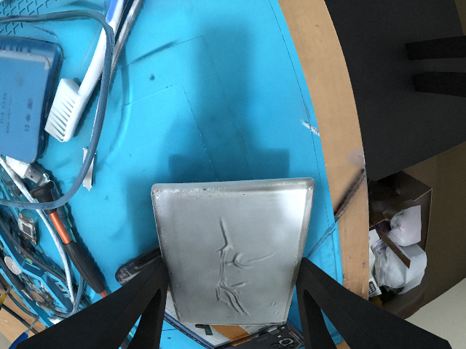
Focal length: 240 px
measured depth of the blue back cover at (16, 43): 9 centimetres
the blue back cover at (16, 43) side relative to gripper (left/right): left
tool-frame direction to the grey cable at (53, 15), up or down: up
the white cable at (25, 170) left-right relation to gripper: left
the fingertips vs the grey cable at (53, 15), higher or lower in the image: lower
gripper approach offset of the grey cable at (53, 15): 4 centimetres
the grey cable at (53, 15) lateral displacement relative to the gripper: 10 centimetres left
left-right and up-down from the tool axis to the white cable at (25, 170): 13 centimetres left and 4 centimetres up
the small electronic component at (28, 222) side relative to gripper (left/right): left
